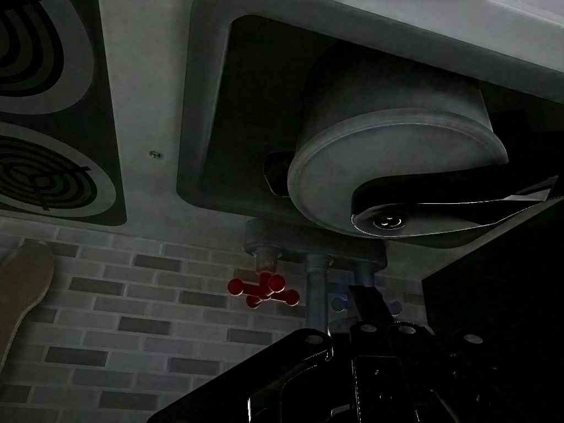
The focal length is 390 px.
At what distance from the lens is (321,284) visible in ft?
1.022

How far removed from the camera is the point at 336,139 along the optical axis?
205 millimetres

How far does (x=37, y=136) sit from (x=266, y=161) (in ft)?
0.474

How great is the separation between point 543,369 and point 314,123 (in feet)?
0.531

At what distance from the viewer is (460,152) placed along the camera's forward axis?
0.667 ft

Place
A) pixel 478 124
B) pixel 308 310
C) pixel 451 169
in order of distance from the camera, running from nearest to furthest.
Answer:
pixel 478 124 < pixel 451 169 < pixel 308 310

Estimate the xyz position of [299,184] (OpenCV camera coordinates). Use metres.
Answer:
(0.011, -0.017, 0.243)

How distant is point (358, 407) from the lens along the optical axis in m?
0.083

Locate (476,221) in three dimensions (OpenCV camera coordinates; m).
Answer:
(0.113, 0.006, 0.225)

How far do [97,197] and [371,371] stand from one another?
0.271 m

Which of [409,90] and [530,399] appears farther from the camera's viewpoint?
[409,90]

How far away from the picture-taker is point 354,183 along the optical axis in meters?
0.230

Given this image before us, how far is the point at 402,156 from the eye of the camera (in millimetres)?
207

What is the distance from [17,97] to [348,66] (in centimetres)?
18.6

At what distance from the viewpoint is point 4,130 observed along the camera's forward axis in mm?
238

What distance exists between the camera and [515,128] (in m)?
0.220

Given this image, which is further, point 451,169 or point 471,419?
point 451,169
